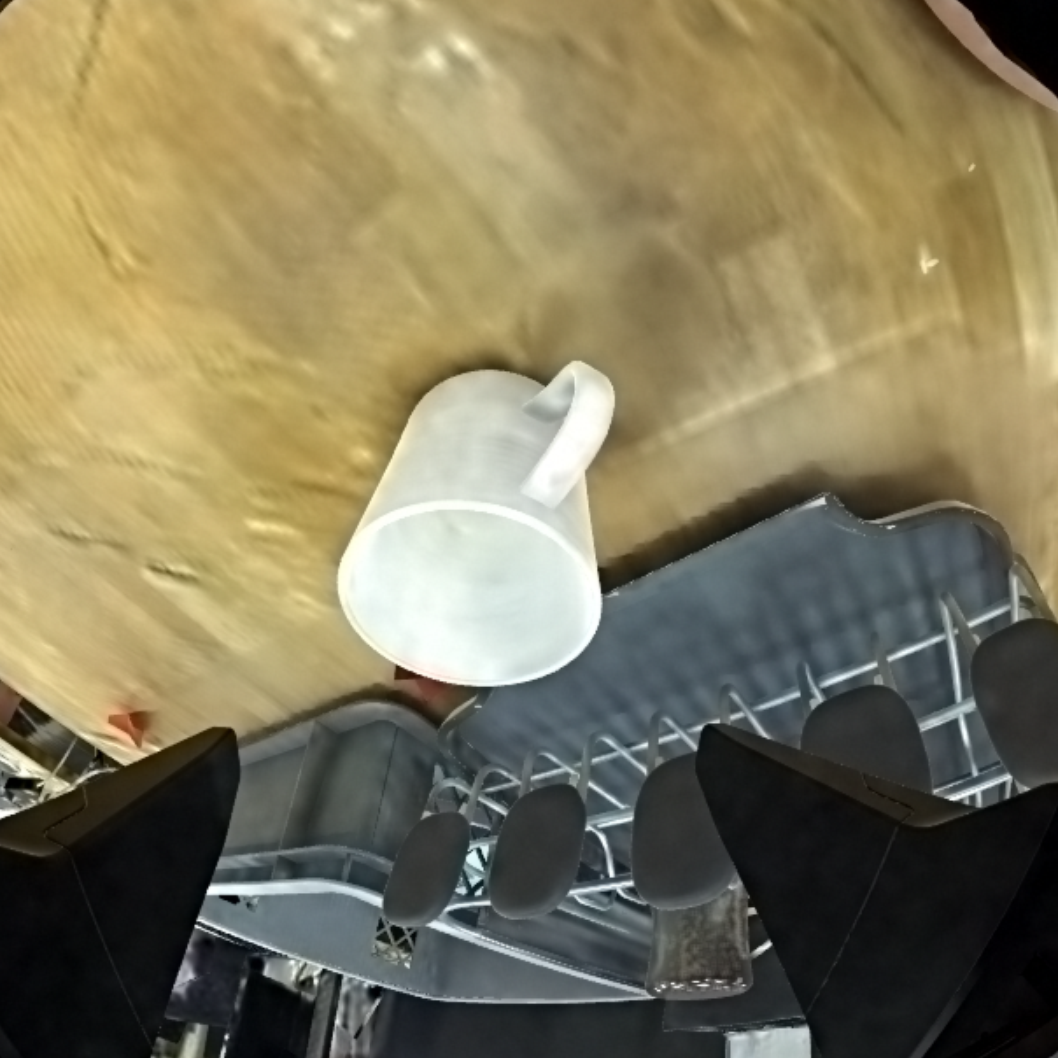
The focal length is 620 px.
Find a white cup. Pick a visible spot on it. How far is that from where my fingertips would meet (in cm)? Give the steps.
Where the fingertips would meet: pixel (475, 759), depth ~ 10.9 cm
White cup: pixel (461, 484), depth ~ 14.7 cm
Forward = object depth - fingertip depth = 14.7 - 10.9 = 3.8 cm
Right of the fingertips ~ -0.1 cm
Down from the fingertips ~ -5.7 cm
Straight-line distance = sqrt(forward**2 + right**2 + down**2) = sqrt(3.8**2 + (-0.1)**2 + (-5.7)**2) = 6.9 cm
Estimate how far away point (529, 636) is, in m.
0.196
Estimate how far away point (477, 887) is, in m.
0.354
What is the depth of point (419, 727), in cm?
35.9
